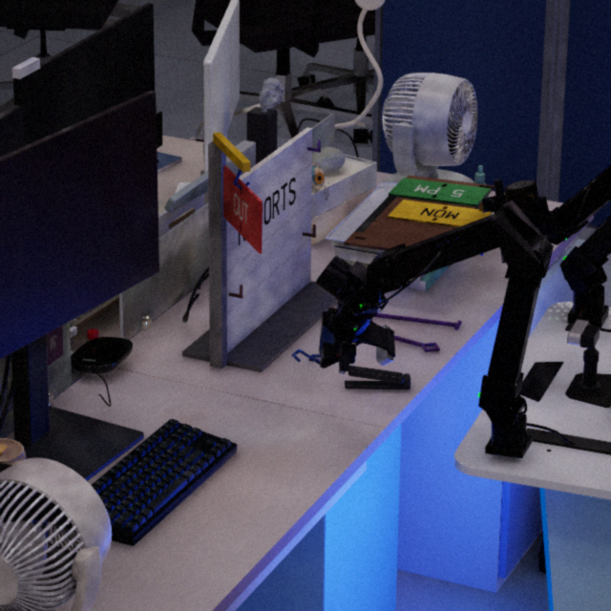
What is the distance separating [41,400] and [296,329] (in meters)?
0.641

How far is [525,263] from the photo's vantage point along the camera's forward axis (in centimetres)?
375.5

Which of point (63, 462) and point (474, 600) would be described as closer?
point (63, 462)

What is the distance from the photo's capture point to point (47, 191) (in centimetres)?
369.9

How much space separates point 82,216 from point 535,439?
88.2cm

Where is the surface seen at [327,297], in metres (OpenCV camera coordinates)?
(0.044, -0.016, 4.530)

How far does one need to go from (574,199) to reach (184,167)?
1161 mm

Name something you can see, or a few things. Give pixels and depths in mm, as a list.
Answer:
- green plaque (462, 195): 4734 mm
- fan (422, 120): 4880 mm
- red plaque (248, 215): 3961 mm
- black keyboard (148, 466): 3828 mm
- stapler (390, 383): 4181 mm

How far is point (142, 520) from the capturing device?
3.675 meters

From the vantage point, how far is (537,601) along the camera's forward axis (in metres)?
4.939

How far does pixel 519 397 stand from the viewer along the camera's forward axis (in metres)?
3.873

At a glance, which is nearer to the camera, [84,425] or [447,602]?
[84,425]

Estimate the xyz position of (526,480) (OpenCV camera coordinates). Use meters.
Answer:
(0.375, 0.297, 3.880)

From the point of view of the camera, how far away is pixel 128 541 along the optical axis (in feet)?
11.965

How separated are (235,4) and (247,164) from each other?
3.819 ft

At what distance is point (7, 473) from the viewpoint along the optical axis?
3226mm

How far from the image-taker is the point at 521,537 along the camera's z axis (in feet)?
16.429
